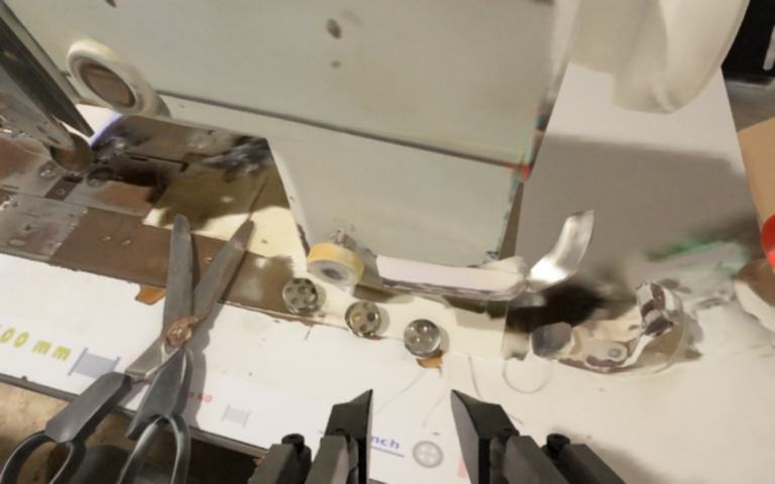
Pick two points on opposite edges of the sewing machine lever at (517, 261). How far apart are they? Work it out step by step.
Actual size ~ 10.8 cm
Endpoints: (394, 288), (590, 246)
Size in the image = sqrt((590 - 394)**2 + (288 - 246)**2) = 200 px
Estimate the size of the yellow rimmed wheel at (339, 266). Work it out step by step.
Actual size ~ 3.6 cm
Endpoints: (307, 256), (362, 274)
Size in the image = sqrt((362 - 307)**2 + (274 - 256)**2) = 58 px
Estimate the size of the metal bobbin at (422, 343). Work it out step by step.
Actual size ~ 2.6 cm
Endpoints: (422, 318), (422, 358)
Size in the image = 358 - 318 = 40 px
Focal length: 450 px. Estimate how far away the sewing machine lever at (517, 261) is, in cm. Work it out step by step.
Depth = focal length * actual size / size in the image = 450 * 10.8 / 200 = 24.3 cm
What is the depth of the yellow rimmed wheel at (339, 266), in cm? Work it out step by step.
Depth = focal length * actual size / size in the image = 450 * 3.6 / 58 = 27.9 cm
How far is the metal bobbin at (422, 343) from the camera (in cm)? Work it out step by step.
Depth = focal length * actual size / size in the image = 450 * 2.6 / 40 = 29.2 cm
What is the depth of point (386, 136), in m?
0.213
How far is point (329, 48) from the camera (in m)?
0.185
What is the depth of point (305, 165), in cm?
25.1
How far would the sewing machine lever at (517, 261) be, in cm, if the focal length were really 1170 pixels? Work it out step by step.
Depth = focal length * actual size / size in the image = 1170 * 10.8 / 200 = 63.2 cm
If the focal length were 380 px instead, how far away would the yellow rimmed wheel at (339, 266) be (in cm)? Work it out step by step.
Depth = focal length * actual size / size in the image = 380 * 3.6 / 58 = 23.6 cm
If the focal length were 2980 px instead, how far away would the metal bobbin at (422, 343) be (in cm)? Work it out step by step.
Depth = focal length * actual size / size in the image = 2980 * 2.6 / 40 = 193.7 cm
